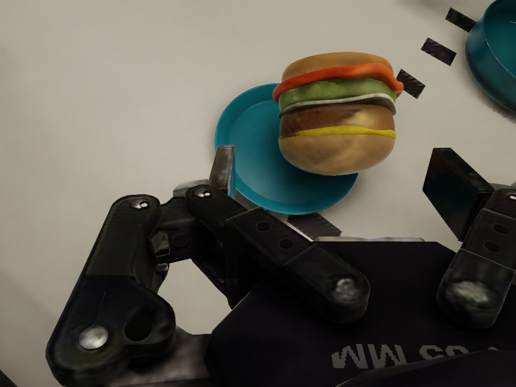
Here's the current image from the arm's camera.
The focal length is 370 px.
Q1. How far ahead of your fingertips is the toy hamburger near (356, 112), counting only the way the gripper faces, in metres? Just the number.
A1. 0.031

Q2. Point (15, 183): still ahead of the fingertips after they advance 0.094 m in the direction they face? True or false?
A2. False

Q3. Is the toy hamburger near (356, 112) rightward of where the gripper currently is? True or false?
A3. True

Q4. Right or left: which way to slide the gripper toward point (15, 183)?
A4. left

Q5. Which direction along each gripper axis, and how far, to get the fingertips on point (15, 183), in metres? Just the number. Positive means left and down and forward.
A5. (+0.176, +0.037, +0.038)

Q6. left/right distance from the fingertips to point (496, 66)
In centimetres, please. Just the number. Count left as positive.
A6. -15.0

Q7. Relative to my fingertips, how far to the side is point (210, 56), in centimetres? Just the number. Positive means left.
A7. +6.7

